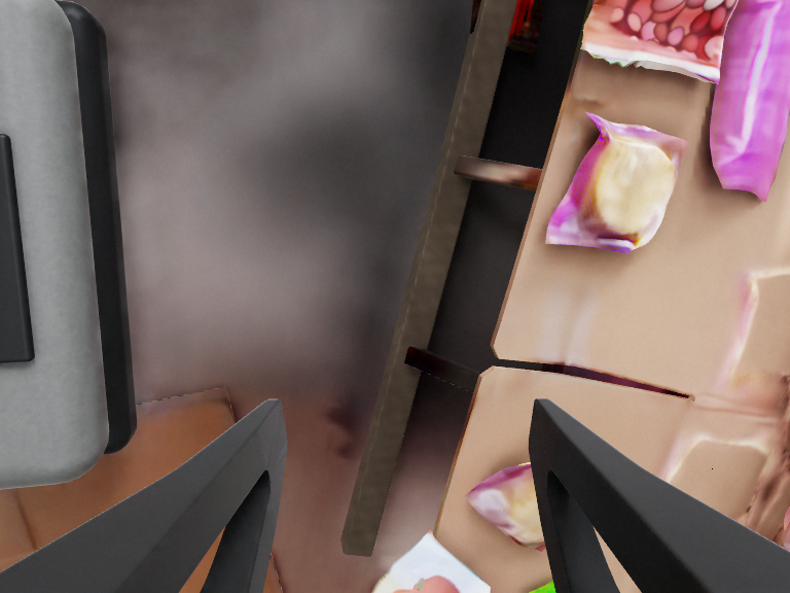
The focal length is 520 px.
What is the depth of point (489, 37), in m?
0.68
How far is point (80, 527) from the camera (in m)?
0.06
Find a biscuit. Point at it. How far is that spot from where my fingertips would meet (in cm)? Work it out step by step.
Where the fingertips would meet: pixel (407, 421), depth ~ 11.3 cm
Biscuit: pixel (638, 187), depth ~ 22.3 cm
Ahead = object depth - fingertip depth = 22.3 - 11.3 = 11.0 cm
Right of the fingertips ~ 10.3 cm
Down from the fingertips ~ -7.4 cm
Straight-line distance = sqrt(ahead**2 + right**2 + down**2) = sqrt(11.0**2 + 10.3**2 + (-7.4)**2) = 16.8 cm
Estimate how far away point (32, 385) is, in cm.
47.4
